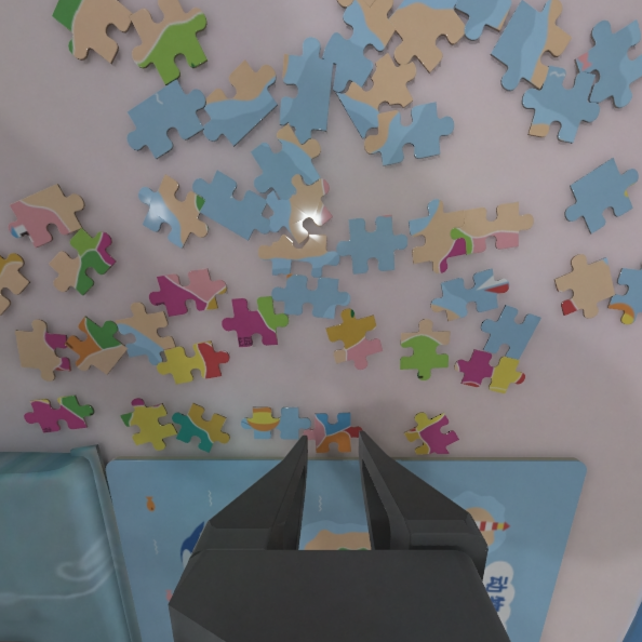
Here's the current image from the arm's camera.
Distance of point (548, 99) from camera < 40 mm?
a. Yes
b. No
b. No
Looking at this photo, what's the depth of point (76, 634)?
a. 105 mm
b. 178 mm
b. 178 mm
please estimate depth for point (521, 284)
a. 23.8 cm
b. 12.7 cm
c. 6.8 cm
b. 12.7 cm
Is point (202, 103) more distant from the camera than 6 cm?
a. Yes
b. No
a. Yes
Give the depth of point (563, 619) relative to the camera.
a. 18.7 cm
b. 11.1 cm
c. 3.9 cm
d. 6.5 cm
a. 18.7 cm
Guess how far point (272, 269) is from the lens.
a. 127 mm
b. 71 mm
a. 127 mm
